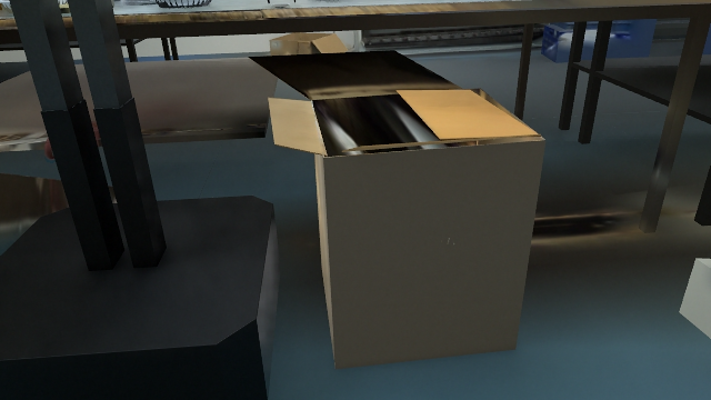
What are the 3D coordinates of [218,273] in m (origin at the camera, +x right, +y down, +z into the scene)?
(-0.288, 0.155, 1.066)

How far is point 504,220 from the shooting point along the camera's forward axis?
102.2cm

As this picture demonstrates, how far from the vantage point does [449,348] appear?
1151 millimetres

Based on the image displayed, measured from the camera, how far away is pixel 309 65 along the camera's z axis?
1.283 meters

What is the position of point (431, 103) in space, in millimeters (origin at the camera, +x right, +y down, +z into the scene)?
(176, -222, 1175)

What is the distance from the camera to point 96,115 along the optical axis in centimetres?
94.7

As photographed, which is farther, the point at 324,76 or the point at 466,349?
the point at 324,76

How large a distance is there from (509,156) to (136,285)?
2.576ft

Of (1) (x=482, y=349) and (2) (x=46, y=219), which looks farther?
(2) (x=46, y=219)

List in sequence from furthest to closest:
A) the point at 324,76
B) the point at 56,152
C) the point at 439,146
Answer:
the point at 439,146 > the point at 324,76 > the point at 56,152

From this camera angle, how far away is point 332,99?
4.228 ft

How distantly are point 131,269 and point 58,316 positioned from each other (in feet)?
0.564

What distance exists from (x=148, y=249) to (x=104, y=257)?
93 mm

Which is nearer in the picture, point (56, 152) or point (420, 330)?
point (56, 152)

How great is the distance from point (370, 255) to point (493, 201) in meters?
0.265

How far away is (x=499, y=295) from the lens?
3.617 ft

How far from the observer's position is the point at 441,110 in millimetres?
1125

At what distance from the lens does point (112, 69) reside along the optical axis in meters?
0.925

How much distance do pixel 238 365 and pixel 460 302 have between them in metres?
0.479

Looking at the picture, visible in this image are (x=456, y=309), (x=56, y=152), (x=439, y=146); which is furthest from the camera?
(x=439, y=146)

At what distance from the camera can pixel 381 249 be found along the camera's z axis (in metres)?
1.015

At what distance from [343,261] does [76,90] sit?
0.614 m

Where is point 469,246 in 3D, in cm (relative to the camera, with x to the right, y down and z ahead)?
(23.2, 9.4, 103.8)
